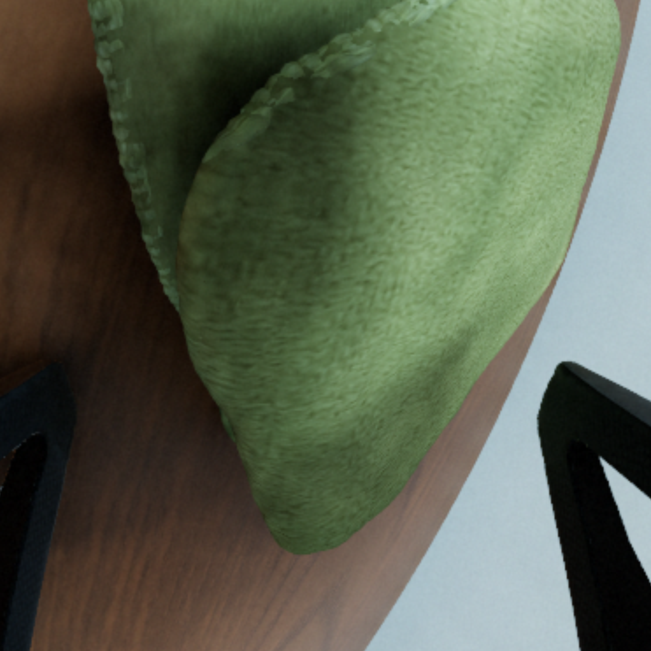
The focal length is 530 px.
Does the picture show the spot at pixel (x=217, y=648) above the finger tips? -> No.
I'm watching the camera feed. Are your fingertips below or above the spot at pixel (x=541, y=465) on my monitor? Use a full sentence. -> In the image, the fingertips are above the spot at pixel (x=541, y=465).
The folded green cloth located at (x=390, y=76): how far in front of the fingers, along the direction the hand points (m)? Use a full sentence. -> The along-axis distance from the fingertips to the folded green cloth located at (x=390, y=76) works out to 0.007 m.
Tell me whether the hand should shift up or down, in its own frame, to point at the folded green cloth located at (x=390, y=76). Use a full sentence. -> In the tool frame, the vertical direction toward the folded green cloth located at (x=390, y=76) is up.
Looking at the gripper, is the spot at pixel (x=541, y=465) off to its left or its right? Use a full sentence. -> For alignment with the spot at pixel (x=541, y=465), the direction of travel is right.
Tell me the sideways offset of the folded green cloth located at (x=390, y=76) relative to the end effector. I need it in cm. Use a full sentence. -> The lateral shift required before the jaws line up with the folded green cloth located at (x=390, y=76) is 1.2 cm to the right.
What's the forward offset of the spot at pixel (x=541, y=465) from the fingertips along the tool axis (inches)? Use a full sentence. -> The fingertips would come level with the spot at pixel (x=541, y=465) after a forward move of 4.3 in.
